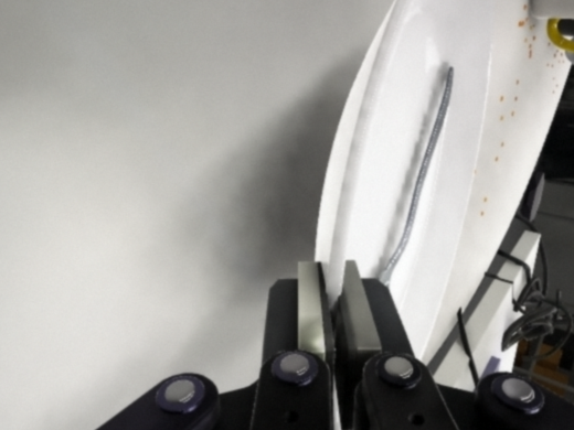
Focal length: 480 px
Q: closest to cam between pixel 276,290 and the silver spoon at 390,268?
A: pixel 276,290
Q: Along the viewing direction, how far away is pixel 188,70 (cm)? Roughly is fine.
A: 15
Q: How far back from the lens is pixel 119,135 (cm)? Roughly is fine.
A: 13
